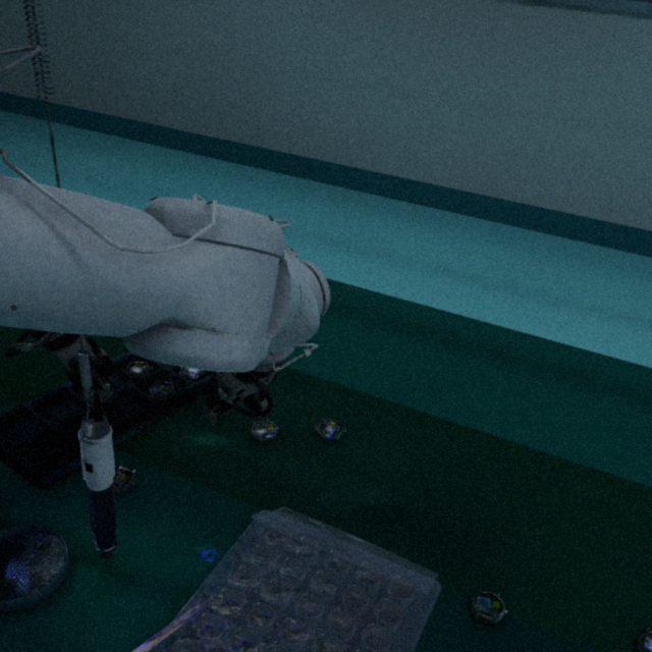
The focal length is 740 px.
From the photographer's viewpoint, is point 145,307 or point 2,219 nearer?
point 2,219

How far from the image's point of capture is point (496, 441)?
1086 millimetres

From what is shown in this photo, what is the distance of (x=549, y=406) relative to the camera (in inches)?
45.92

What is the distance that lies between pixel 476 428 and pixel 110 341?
62.5 centimetres

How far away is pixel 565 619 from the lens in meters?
0.826

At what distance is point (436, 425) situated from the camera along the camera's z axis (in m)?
1.111

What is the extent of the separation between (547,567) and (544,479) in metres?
0.160

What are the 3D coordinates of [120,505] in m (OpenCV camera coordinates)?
(-0.261, 0.228, 0.935)

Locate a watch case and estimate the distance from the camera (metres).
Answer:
(492, 610), 0.819 metres

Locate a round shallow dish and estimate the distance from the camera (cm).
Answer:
[20,549], 85.8 cm

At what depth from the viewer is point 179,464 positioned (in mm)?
1008

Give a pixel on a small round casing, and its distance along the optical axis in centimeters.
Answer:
(261, 429), 106.3 centimeters

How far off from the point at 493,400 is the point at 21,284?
2.886 feet

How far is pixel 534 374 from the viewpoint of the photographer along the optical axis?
124.3 cm

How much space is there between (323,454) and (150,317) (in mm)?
616

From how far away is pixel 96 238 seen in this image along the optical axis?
0.439m

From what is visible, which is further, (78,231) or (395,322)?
(395,322)

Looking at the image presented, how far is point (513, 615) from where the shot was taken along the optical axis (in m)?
0.826

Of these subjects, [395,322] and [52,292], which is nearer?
[52,292]

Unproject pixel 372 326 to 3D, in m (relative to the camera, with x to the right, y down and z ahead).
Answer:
(0.085, 0.001, 1.348)
